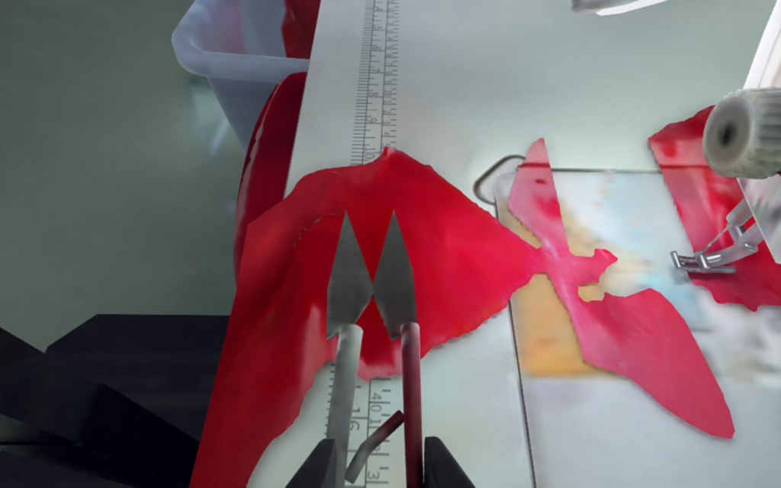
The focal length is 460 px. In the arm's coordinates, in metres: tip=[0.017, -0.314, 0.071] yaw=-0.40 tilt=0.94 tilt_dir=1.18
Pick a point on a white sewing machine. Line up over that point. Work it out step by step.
White sewing machine: at (769, 198)
Going straight down, the gripper lands: below the picture
Error right in the picture ≈ 0.133 m
Error up in the picture ≈ 0.081 m
Picture right, in the arm's axes = (cos(yaw), sin(yaw)) = (cos(-0.40), sin(-0.40)) = (0.921, -0.389)
Picture up, in the arm's axes = (-sin(yaw), cos(yaw)) = (0.389, 0.921)
Move = error right · picture right + error up · picture up = 0.133 · (0.921, -0.389) + 0.081 · (0.389, 0.921) = (0.154, 0.023) m
Goal = tip + move = (0.017, -0.314) + (0.154, 0.023) = (0.171, -0.291) m
Distance to move = √(0.154² + 0.023²) = 0.156 m
Lined up before the move (within 0.02 m)? 0.156 ≥ 0.02, so no
